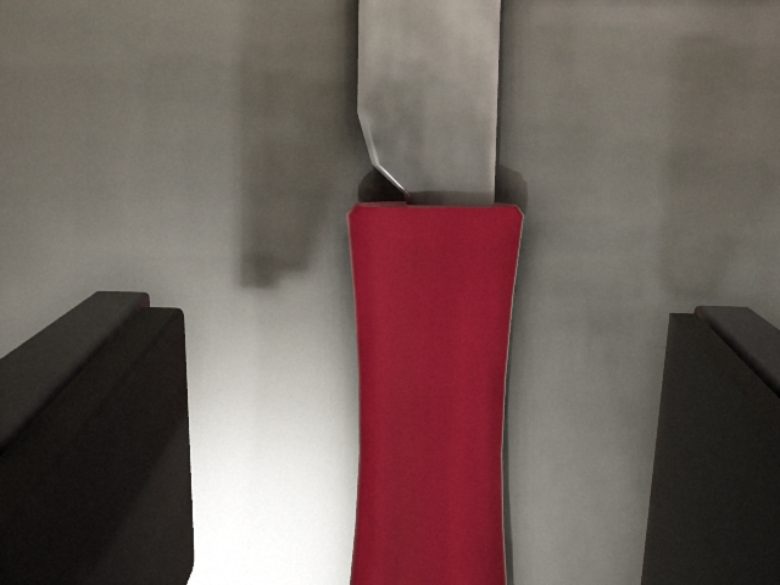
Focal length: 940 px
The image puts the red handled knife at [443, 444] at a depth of ninety-eight millimetres.
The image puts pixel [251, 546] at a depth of one hundred eight millimetres.
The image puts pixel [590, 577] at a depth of one hundred eight millimetres.
